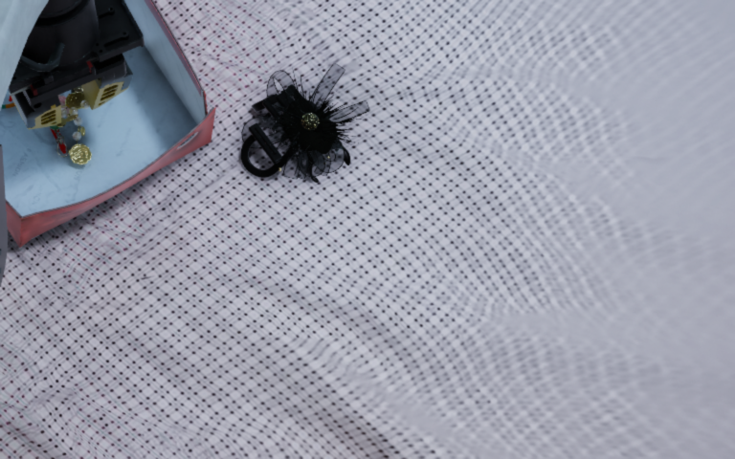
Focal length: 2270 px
- depth of the gold flower pearl earring near (77, 99)
(in m) Tell me briefly.
- It's roughly 1.62m from the lens.
- Give me the depth of the surface at (125, 96). (in m) Tell me briefly.
- It's roughly 1.68m from the lens.
- The surface at (26, 188) vs the surface at (3, 20): is the first one nearer the camera? Return a boolean.
- False
- In terms of distance to the camera, which is greater: the surface at (62, 0) or the surface at (149, 83)? Tell me briefly.
- The surface at (149, 83) is deeper.
- I need to know: is the surface at (32, 98) over 3m from the camera? Return a boolean.
- False
- Measure the surface at (32, 98) to the surface at (62, 0), straight line. (in m) Tell me briefly.
- It's about 0.09m.
